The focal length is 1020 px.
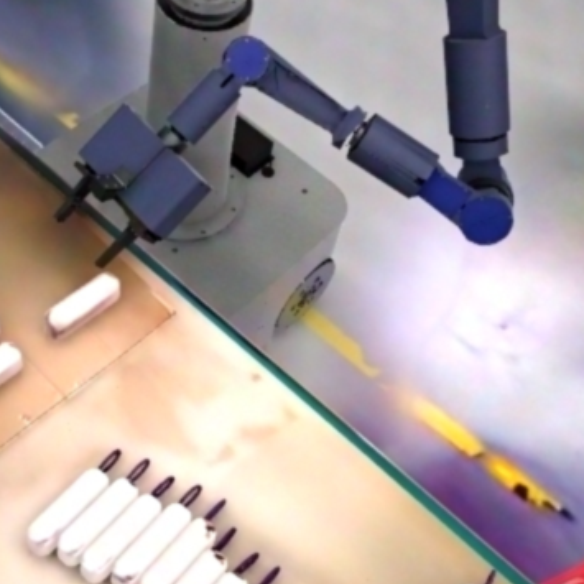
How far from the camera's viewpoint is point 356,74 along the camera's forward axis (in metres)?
2.796

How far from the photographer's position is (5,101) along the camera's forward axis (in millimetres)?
2537

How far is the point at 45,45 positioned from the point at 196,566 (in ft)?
6.372

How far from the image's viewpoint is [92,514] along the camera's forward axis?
108.5 centimetres

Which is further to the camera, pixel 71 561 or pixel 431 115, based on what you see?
pixel 431 115

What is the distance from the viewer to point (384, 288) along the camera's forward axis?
2396mm

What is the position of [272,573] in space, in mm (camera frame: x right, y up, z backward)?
(-22, -296, -1092)

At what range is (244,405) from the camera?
1.232 meters

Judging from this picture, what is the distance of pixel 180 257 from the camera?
195.8 cm

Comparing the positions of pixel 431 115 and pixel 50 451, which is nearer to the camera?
pixel 50 451

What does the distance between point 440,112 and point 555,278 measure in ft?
1.864

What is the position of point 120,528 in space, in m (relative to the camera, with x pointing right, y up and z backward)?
(-0.182, -0.251, -1.082)

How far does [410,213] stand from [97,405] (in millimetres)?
1477

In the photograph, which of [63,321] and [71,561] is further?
[63,321]

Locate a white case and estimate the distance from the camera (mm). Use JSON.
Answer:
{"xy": [140, 514], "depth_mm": 1095}

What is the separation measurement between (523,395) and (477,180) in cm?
110.4

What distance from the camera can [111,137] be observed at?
119.2cm

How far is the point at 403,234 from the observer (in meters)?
2.499
